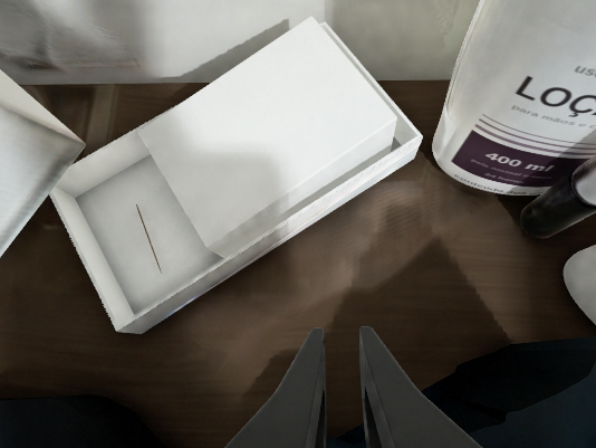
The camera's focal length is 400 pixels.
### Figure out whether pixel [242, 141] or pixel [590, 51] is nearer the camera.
Pixel [590, 51].

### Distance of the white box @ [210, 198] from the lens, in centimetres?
Around 18.5 centimeters.

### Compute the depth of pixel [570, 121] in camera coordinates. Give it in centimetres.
Around 13.2 centimeters.

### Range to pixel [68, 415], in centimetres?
Around 16.2 centimeters.

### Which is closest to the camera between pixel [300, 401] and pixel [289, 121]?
Pixel [300, 401].

